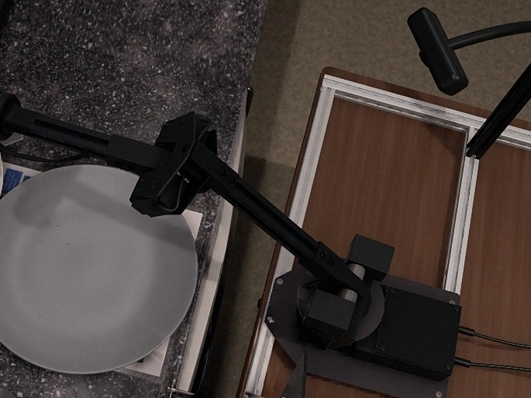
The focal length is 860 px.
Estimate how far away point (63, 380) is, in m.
0.975
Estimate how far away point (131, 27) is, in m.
1.184
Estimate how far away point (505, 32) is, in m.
0.826
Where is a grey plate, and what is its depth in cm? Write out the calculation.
Pixel: (30, 259)
Endpoints: (0, 199), (164, 342)
Apparent size = √((164 - 0)² + (342 - 199)²) = 218 px
True size ≈ 26.5 cm
Distance from the camera = focal length × true size / apparent size = 860 × 26.5 / 218 = 104.5 cm
